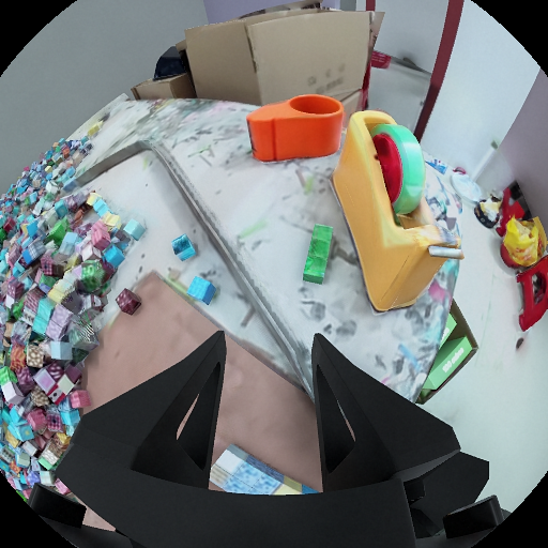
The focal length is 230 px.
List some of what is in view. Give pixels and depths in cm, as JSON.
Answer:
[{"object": "yellow tape dispenser", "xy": [369, 198], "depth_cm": 20.1}, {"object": "orange plastic cup holder", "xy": [303, 119], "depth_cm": 25.7}, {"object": "green block", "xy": [319, 267], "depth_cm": 22.3}]

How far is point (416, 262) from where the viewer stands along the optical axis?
0.15 metres

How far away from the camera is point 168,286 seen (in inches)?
9.73

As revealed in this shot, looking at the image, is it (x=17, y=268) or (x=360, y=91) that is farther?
(x=360, y=91)

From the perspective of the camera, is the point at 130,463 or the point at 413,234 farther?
the point at 413,234

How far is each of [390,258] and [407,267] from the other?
24mm

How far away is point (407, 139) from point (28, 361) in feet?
1.41

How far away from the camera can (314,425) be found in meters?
0.18

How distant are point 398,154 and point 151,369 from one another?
1.034 ft

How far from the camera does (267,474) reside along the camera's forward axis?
0.486 ft

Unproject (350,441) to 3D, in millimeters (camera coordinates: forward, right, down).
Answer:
(73, 31, 67)

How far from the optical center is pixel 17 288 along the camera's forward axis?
186 mm

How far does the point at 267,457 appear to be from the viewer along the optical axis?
0.17m

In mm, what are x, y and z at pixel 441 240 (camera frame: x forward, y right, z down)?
(140, 124, -25)

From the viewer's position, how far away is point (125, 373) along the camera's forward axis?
0.21m

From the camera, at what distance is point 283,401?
0.19 meters

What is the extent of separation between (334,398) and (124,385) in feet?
0.78
